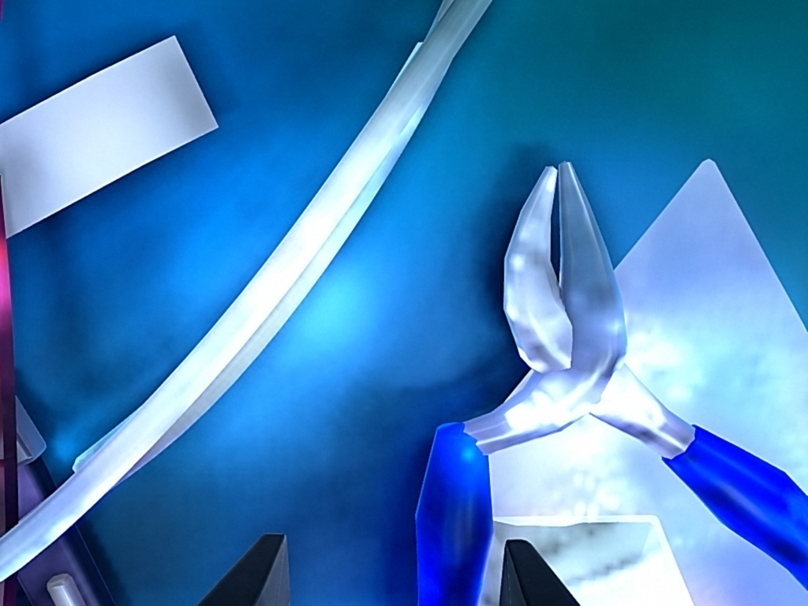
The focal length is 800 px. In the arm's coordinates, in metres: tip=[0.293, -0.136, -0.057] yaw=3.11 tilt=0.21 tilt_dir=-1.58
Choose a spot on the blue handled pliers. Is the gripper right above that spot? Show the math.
Blue handled pliers: pixel (573, 321)
Going straight down, the gripper lands at: (398, 507)
Error right in the picture ≈ 0.023 m
Error up in the picture ≈ 0.034 m
Picture right, in the arm's axes = (cos(yaw), sin(yaw)) = (cos(3.11), sin(3.11)) = (-1.000, 0.032)
Picture up, in the arm's axes = (-sin(yaw), cos(yaw)) = (-0.032, -1.000)
Move = error right × picture right + error up × picture up = 0.023 × (-1.000, 0.032) + 0.034 × (-0.032, -1.000) = (-0.024, -0.033) m
Goal = tip + move = (0.293, -0.136) + (-0.024, -0.033) = (0.269, -0.169) m
Distance to move = √((-0.024)² + (-0.033)²) = 0.041 m
Lined up (within 0.02 m)? 0.041 ≥ 0.02, so no
